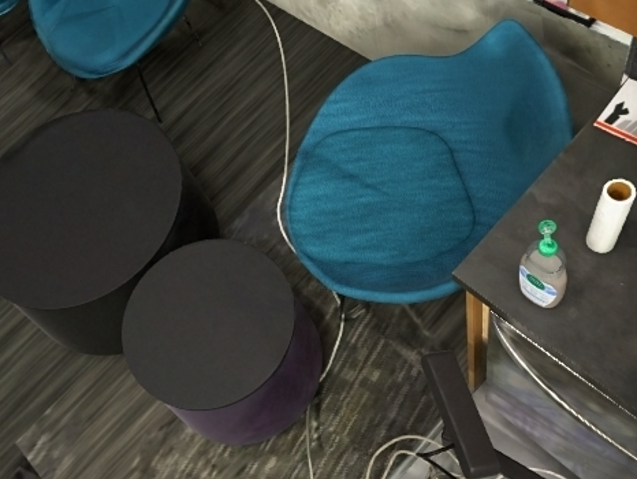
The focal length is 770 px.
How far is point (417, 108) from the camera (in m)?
2.305
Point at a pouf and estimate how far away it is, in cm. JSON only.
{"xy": [116, 200], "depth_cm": 246.8}
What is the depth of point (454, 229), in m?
2.121
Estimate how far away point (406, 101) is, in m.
2.312
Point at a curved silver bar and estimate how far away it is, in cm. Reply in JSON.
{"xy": [531, 374], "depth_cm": 151.8}
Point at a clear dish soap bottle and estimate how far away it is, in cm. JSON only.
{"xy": [544, 275], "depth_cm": 137.9}
